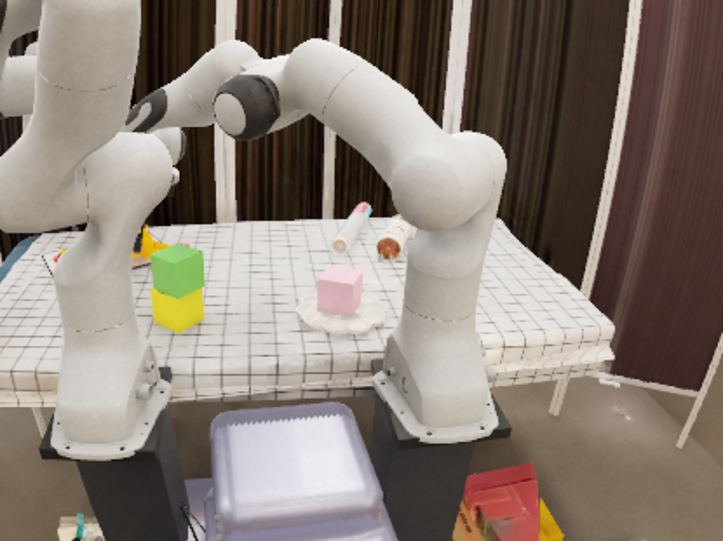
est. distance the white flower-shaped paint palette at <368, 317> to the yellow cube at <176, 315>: 36.0 centimetres
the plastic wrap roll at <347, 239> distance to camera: 134.7 centimetres
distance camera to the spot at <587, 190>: 163.5 centimetres
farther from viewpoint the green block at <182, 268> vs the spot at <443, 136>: The green block at <182, 268>
